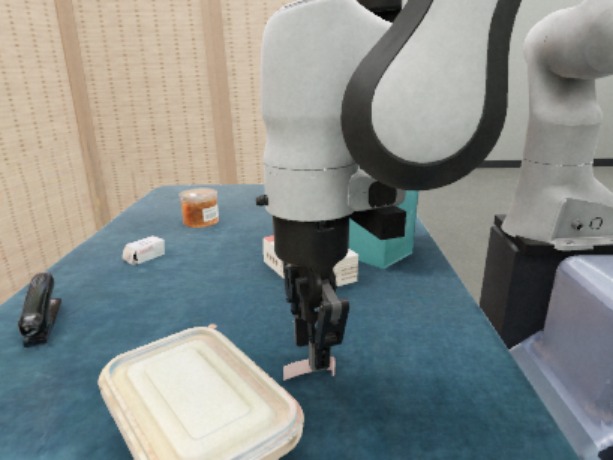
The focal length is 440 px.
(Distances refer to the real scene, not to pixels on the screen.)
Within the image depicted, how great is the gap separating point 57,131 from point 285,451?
142.2 centimetres

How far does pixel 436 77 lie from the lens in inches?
10.19

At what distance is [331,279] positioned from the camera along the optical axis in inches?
16.49

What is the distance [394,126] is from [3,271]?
4.545ft

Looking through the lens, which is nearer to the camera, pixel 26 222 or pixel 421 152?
pixel 421 152

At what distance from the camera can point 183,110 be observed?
1.565 m

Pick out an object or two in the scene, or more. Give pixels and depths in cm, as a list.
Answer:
- small white box [149, 246]: 79.4 cm
- black stapler [45, 316]: 55.2 cm

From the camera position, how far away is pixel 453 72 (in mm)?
258

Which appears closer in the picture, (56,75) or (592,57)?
(592,57)

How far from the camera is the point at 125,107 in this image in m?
1.519

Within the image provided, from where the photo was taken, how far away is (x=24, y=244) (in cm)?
132.3

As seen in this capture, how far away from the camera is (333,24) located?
0.344 m

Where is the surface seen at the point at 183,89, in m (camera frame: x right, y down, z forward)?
(-0.432, -0.489, 1.542)

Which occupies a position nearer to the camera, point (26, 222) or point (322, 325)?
point (322, 325)

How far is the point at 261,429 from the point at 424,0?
31.3 centimetres

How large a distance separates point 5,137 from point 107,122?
34.8 centimetres

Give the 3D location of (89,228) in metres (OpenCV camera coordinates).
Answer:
(-0.795, -0.003, 1.577)

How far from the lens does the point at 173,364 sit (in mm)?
405
